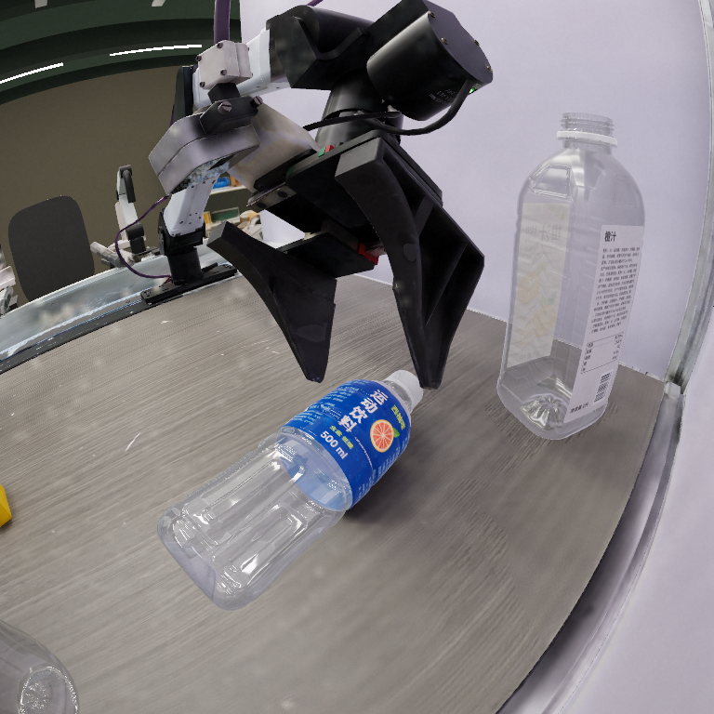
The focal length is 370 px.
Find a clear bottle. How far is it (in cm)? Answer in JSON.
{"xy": [309, 471], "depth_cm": 17.7}
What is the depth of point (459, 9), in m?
0.355
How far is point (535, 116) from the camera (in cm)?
37.4
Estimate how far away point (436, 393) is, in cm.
32.4
